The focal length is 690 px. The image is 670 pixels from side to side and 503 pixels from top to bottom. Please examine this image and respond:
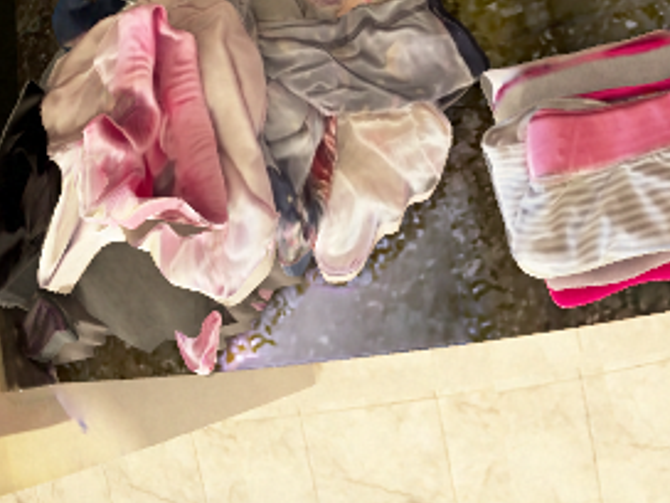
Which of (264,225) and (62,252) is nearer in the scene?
(264,225)

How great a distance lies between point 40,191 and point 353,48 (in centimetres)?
33.0

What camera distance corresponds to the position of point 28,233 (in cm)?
64.1

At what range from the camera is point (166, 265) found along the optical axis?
575 millimetres

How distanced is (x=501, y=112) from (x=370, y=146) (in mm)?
123

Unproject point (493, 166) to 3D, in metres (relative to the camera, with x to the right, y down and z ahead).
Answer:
(0.129, -0.069, 0.544)

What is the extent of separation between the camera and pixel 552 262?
0.524m

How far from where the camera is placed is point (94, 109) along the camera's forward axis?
0.575 meters

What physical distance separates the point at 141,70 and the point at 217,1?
0.317ft

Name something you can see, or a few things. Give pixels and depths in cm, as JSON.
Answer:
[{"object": "grey garment", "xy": [291, 139], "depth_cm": 59.1}, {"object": "grey shorts", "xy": [424, 67], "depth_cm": 62.9}]

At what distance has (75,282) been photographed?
0.729m

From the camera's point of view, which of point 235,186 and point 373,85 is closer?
point 235,186

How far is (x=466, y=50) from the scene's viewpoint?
62.7 centimetres

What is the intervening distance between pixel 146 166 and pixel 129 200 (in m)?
0.052

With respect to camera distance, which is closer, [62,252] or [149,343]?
[62,252]

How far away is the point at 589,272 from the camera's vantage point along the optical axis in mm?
528

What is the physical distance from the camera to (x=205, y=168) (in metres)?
0.569

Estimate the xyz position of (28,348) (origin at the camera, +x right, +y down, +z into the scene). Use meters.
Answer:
(-0.374, 0.121, 0.777)
